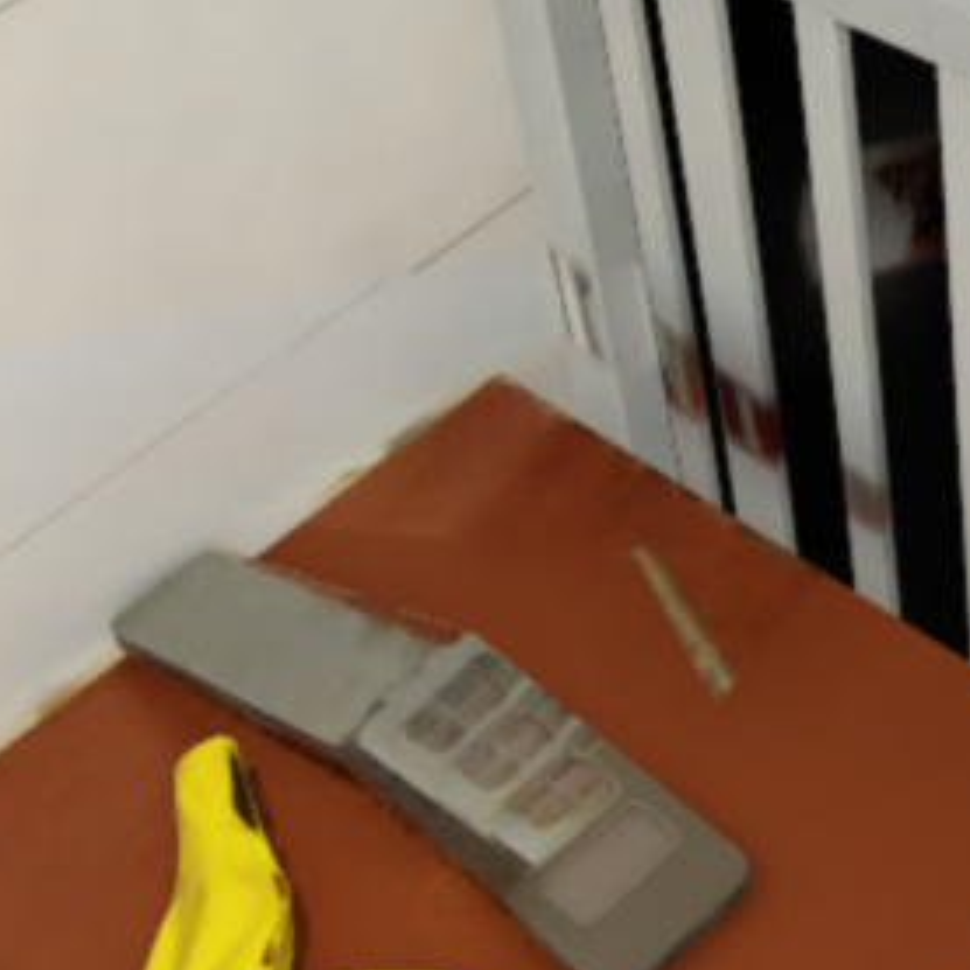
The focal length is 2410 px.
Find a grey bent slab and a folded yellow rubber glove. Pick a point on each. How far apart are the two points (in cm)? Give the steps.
Grey bent slab: pixel (351, 698), depth ~ 126.8 cm
Folded yellow rubber glove: pixel (246, 954), depth ~ 116.6 cm
Offset across the image ~ 11.9 cm
Depth offset = 126.8 - 116.6 = 10.2 cm
Distance = sqrt(offset across the image**2 + depth offset**2) = sqrt(11.9**2 + 10.2**2) = 15.7 cm
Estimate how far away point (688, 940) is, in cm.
120.4
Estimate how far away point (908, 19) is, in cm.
114.3
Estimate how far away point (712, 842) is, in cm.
122.9
